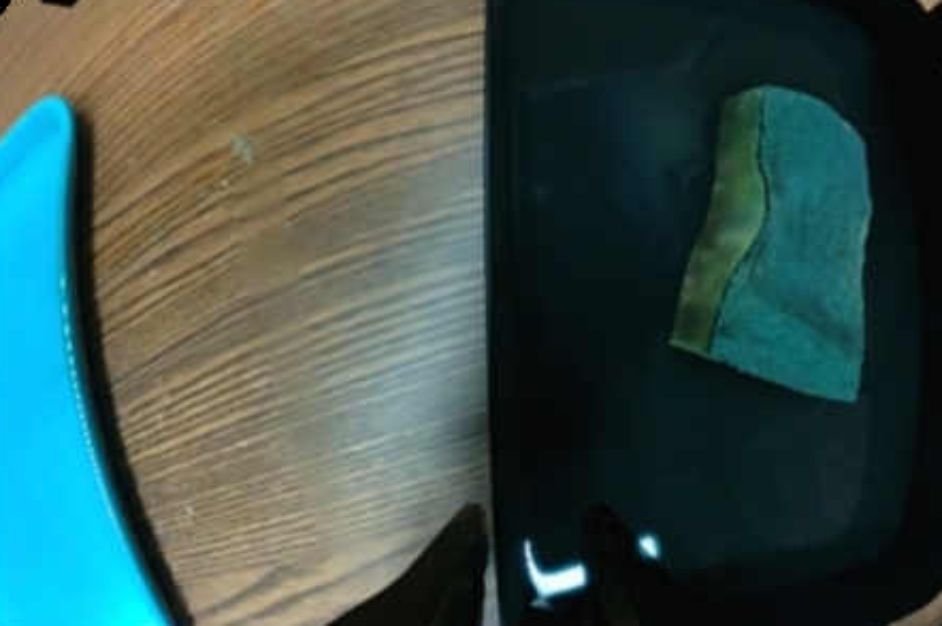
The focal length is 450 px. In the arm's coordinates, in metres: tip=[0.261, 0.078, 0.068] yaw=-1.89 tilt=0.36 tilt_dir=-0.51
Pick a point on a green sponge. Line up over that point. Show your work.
Green sponge: at (783, 299)
Spot straight below the gripper: (524, 478)
Offset right in the picture ≈ 0.073 m
Offset up in the picture ≈ 0.053 m
Picture right, in the arm's axes = (cos(yaw), sin(yaw)) = (cos(-1.89), sin(-1.89)) = (-0.314, -0.949)
Picture up, in the arm's axes = (-sin(yaw), cos(yaw)) = (0.949, -0.314)
Move = offset right * picture right + offset up * picture up = 0.073 * (-0.314, -0.949) + 0.053 * (0.949, -0.314) = (0.027, -0.086) m
Goal = tip + move = (0.261, 0.078) + (0.027, -0.086) = (0.288, -0.008) m
Distance to move = sqrt(0.027^2 + (-0.086)^2) = 0.090 m
Lined up before moving (within 0.02 m)? 0.090 >= 0.02, so no
